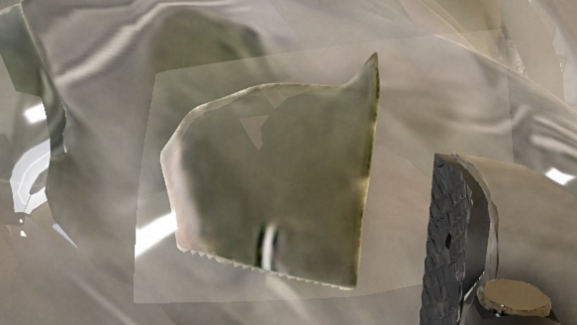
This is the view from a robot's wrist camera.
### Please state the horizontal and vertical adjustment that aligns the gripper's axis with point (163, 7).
12 millimetres left, 24 millimetres up

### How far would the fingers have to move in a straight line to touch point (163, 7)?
102 millimetres

